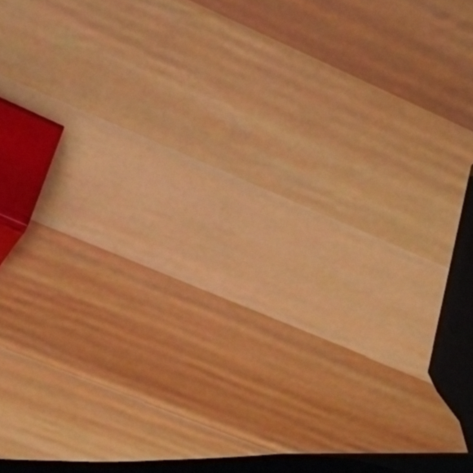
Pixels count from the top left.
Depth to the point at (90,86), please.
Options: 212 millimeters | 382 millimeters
212 millimeters
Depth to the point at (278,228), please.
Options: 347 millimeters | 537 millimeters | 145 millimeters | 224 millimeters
224 millimeters
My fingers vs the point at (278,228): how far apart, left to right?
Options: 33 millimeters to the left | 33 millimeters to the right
33 millimeters to the right
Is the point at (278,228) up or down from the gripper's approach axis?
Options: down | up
down
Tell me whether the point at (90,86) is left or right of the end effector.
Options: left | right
left
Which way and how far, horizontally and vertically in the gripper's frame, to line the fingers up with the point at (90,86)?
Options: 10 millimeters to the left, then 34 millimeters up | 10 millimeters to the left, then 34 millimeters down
10 millimeters to the left, then 34 millimeters down
